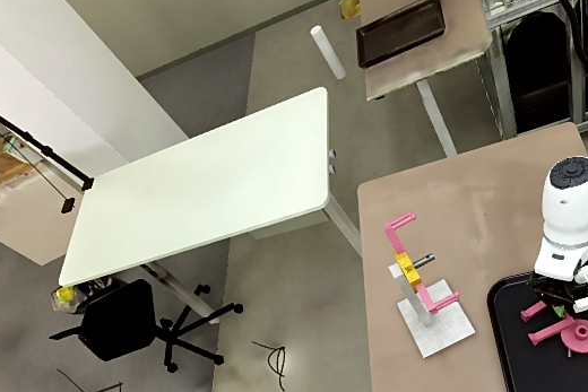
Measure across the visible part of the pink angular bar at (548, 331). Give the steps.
True size ~ 9.4 cm
Endpoints: (533, 343), (570, 316)
Size in the image = sqrt((570 - 533)**2 + (343 - 316)**2) = 46 px
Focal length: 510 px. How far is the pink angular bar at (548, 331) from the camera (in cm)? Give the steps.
Depth = focal length * true size / size in the image = 510 * 9.4 / 46 = 104.2 cm
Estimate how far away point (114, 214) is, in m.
1.97
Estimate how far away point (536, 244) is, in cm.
119.2
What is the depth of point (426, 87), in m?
1.81
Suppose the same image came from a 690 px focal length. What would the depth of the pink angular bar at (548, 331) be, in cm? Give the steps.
Depth = focal length * true size / size in the image = 690 * 9.4 / 46 = 141.0 cm
